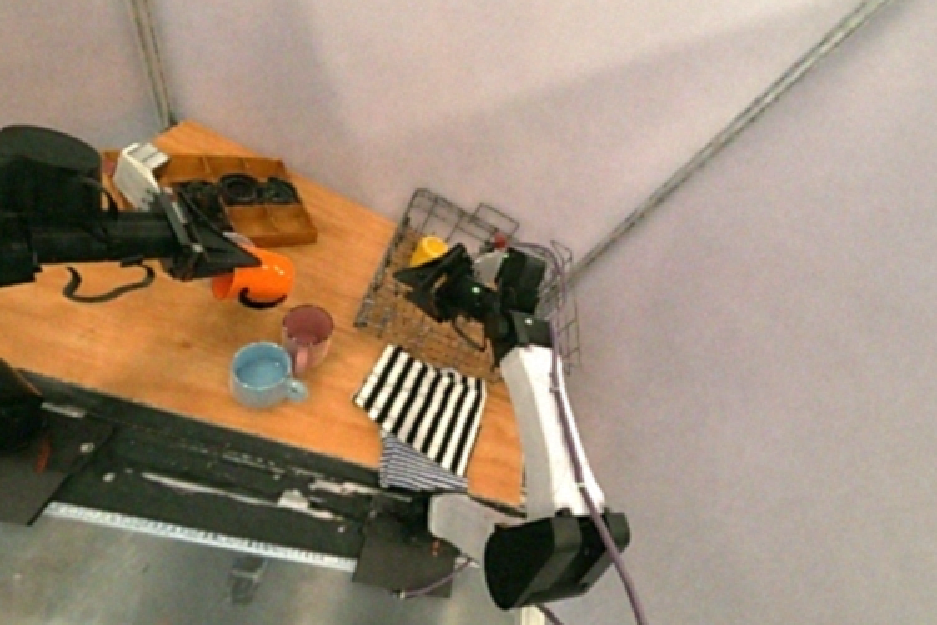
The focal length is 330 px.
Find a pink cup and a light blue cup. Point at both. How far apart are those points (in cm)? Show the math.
Pink cup: at (304, 325), depth ≈ 69.6 cm
Light blue cup: at (254, 370), depth ≈ 64.3 cm
Difference across the image ≈ 11.3 cm
Depth difference = 69.6 - 64.3 = 5.3 cm
Straight-line distance = √(difference across the image² + depth difference²) = √(11.3² + 5.3²) = 12.5 cm
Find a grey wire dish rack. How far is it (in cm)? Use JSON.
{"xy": [397, 244], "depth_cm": 94.0}
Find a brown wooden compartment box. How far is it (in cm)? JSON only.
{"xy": [284, 220], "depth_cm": 84.8}
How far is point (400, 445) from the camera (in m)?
0.69
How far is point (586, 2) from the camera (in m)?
0.61
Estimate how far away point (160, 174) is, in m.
0.42
